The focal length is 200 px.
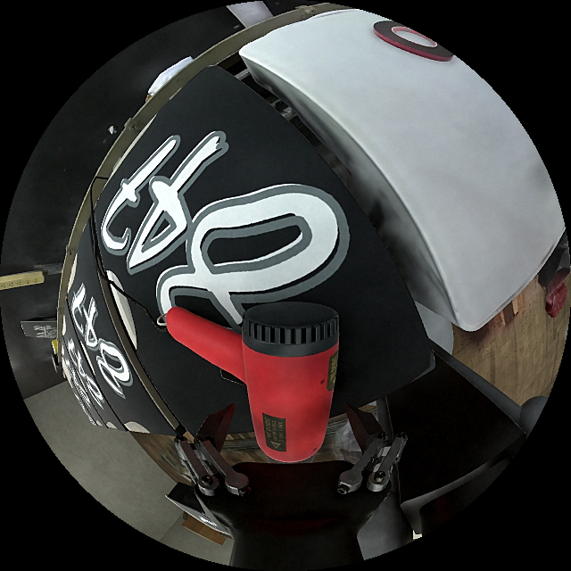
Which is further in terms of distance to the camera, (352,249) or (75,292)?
(75,292)

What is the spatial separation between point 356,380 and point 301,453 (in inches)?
3.64

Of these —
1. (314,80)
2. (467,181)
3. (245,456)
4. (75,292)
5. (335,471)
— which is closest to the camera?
(335,471)

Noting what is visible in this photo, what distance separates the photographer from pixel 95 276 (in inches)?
11.78

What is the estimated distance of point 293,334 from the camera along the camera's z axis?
0.388 ft

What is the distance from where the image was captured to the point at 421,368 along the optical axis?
15.9 centimetres

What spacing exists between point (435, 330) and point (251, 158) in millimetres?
805

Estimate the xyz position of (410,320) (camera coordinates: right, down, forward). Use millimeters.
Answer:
(119, 33, 159)

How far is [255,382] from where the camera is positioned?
12.6 centimetres

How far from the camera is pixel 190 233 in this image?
0.209m

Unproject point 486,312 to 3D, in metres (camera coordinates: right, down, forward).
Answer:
(0.217, 0.029, 0.132)

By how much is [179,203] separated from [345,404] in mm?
289

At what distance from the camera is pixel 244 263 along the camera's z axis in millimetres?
195

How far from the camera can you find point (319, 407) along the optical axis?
12.6 centimetres

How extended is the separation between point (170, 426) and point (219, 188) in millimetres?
445

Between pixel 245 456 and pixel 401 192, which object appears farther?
pixel 245 456

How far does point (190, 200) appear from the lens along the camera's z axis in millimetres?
205
